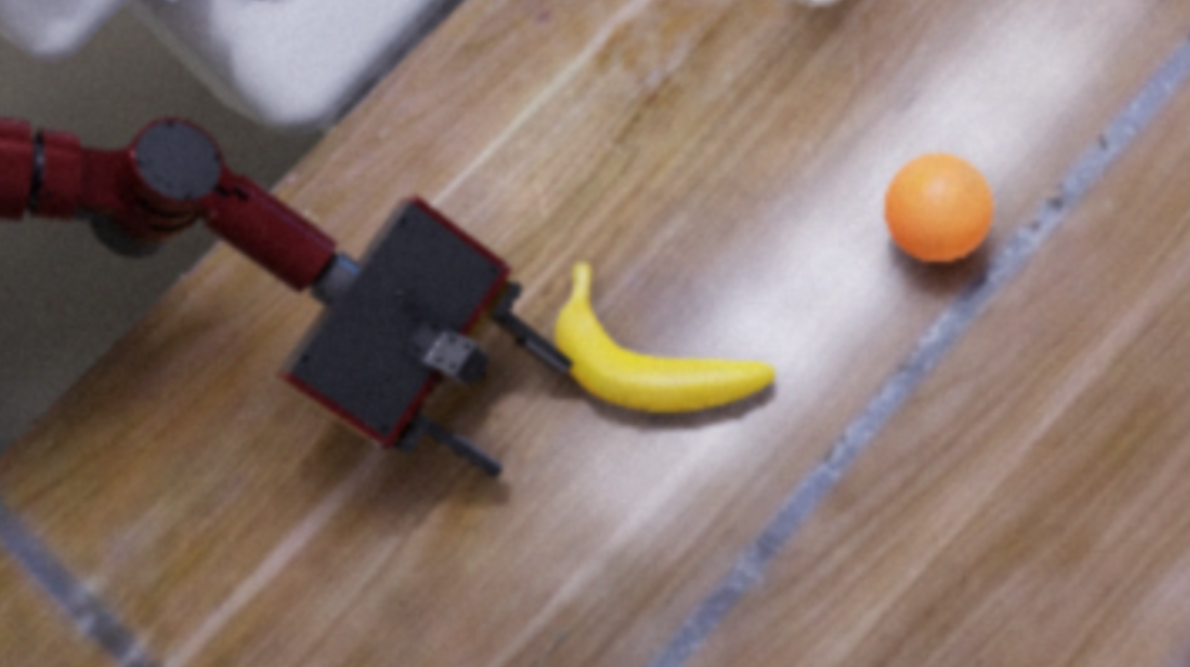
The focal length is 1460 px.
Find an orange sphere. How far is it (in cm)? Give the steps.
Pixel: (943, 229)
Opposite edges: (885, 207), (992, 207)
Size in pixels = 992 - 885 = 107 px
Actual size: about 7.2 cm
Distance = focal length * actual size / size in pixels = 1460 * 7.2 / 107 = 98.2 cm
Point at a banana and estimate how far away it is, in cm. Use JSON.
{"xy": [641, 380], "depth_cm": 101.2}
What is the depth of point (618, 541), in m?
1.018
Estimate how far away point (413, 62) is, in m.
1.150
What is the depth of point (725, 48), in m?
1.124
